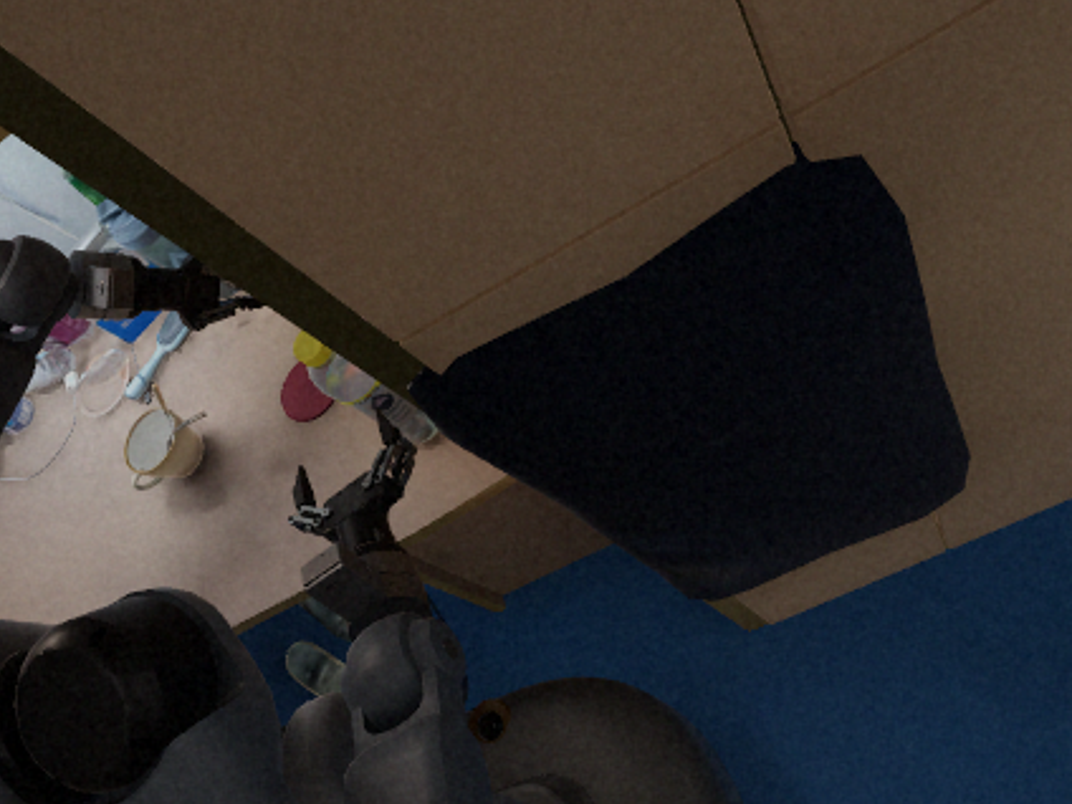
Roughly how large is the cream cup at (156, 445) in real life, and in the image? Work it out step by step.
Actual span ≈ 10.2 cm
Opposite edges: (123, 458), (195, 432)
Apparent span = √((195 - 123)² + (458 - 432)²) = 77 px
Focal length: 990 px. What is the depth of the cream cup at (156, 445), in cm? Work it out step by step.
Depth = focal length · actual span / apparent span = 990 · 10.2 / 77 = 131.1 cm
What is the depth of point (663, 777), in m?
1.351
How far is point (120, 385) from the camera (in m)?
1.492
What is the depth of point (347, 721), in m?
0.934
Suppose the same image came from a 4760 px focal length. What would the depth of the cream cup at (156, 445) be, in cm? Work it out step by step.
Depth = focal length · actual span / apparent span = 4760 · 10.2 / 77 = 630.5 cm
